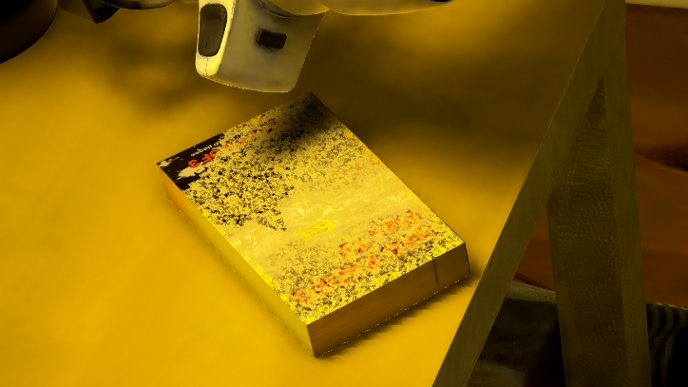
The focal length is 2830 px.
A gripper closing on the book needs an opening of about 0.11 m.
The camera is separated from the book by 1.64 m.
